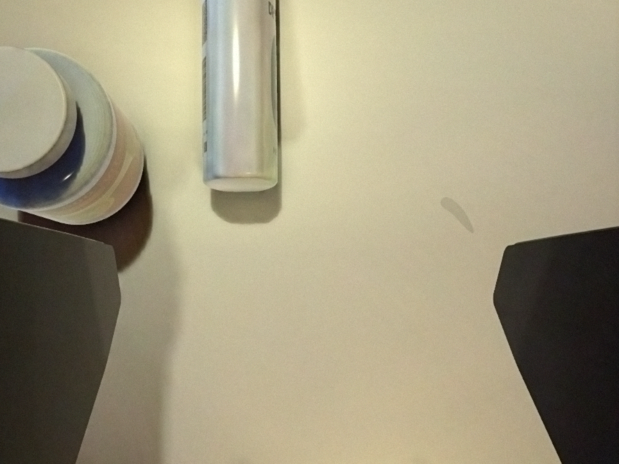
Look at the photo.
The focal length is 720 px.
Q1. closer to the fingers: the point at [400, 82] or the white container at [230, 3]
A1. The white container at [230, 3].

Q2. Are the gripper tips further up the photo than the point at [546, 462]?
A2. Yes.

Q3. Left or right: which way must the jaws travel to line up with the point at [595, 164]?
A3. Right.

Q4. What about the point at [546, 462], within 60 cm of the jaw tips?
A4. Yes.

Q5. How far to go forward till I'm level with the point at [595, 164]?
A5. 17.8 cm.

